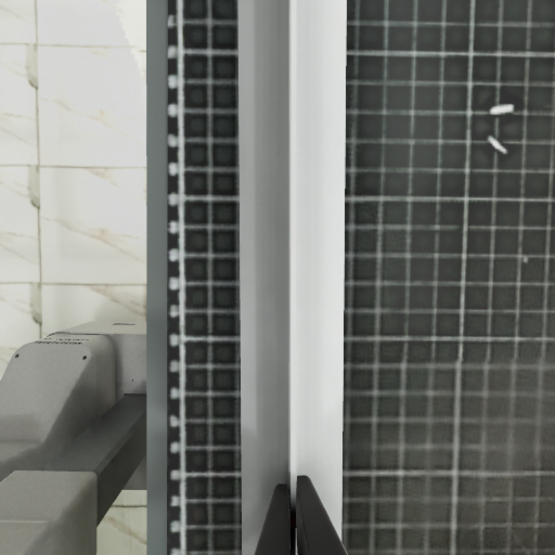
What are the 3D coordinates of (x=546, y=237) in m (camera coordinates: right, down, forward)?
(0.097, -0.014, 0.110)

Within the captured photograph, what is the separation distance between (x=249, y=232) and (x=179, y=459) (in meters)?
0.09

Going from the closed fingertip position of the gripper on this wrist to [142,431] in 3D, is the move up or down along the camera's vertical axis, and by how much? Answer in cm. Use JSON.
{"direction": "down", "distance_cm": 34.8}

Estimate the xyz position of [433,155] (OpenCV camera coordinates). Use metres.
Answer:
(0.055, -0.043, 0.108)

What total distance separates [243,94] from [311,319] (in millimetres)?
63

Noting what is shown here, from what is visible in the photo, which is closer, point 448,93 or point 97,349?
point 448,93

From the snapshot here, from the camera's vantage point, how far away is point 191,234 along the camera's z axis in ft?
0.35

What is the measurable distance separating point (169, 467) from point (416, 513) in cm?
9.3

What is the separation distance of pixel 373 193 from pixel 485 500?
0.396ft

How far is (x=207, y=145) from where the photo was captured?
10.7cm

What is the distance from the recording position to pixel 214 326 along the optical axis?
11.0 cm

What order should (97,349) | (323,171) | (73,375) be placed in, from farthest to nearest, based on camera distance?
(97,349)
(73,375)
(323,171)

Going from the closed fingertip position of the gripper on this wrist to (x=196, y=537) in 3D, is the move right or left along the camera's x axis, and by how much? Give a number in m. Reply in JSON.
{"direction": "left", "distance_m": 0.034}

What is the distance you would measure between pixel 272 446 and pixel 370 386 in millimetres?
44

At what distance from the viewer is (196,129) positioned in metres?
0.11

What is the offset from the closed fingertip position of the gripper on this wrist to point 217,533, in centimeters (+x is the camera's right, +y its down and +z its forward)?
(-2.6, 3.4, 2.9)

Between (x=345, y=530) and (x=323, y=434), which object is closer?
(x=323, y=434)

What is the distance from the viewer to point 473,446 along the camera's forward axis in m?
0.11

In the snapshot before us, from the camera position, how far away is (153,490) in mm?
114

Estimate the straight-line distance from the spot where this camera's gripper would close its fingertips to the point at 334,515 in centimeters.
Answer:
1.4

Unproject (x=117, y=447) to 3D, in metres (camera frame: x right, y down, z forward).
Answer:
(-0.360, 0.382, 0.689)

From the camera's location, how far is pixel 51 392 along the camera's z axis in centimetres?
77.9

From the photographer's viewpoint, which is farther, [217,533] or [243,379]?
[217,533]

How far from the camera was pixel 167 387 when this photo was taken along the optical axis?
0.11 metres

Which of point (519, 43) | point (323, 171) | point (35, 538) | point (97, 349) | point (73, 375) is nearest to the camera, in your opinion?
point (323, 171)

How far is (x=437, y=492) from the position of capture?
113mm
